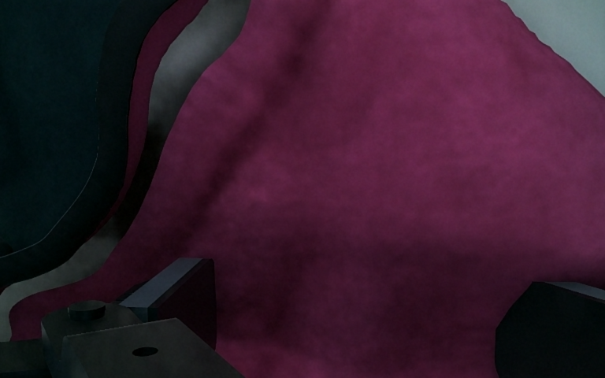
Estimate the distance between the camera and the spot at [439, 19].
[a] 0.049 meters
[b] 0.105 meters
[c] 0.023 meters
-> [b]
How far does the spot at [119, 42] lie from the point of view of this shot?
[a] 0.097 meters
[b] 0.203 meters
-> [a]
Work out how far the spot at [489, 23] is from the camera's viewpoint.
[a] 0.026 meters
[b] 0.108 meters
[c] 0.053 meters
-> [b]
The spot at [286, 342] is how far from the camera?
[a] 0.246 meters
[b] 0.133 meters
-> [b]
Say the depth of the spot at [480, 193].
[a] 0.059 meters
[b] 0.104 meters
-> [b]
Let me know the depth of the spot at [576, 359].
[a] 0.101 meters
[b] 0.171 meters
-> [a]
